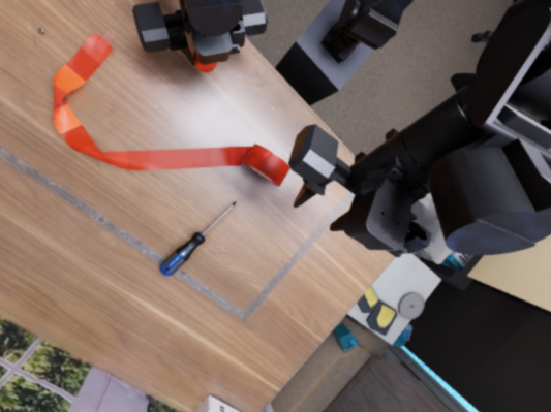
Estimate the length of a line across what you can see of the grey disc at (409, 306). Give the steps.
Physical size ≈ 15.4 cm
Opposite edges: (401, 315), (421, 295)
Size in the image = √((421 − 401)² + (315 − 295)²) = 28 px
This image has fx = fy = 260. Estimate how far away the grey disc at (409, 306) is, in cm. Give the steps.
Distance = focal length × physical size / size in the image = 260 × 15.4 / 28 = 143.0 cm
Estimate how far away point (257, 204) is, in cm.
58.9
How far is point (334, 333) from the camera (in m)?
1.706
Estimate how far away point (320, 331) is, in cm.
67.9
